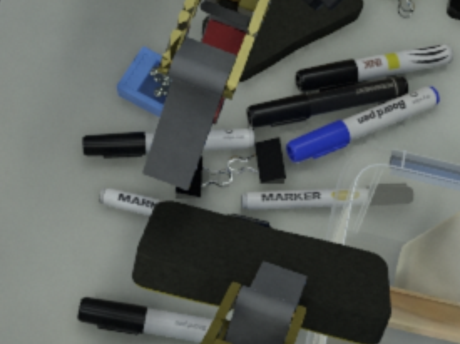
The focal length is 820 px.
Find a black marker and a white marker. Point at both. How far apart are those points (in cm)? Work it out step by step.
Black marker: pixel (325, 102), depth ≈ 65.2 cm
White marker: pixel (383, 112), depth ≈ 65.2 cm
Difference in the image plane ≈ 4.7 cm
Depth difference = 65.2 − 65.2 = 0.0 cm
Straight-line distance = √(difference in the image plane² + depth difference²) = √(4.7² + 0.0²) = 4.7 cm
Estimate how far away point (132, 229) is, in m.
0.63
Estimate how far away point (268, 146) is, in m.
0.65
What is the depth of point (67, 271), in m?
0.61
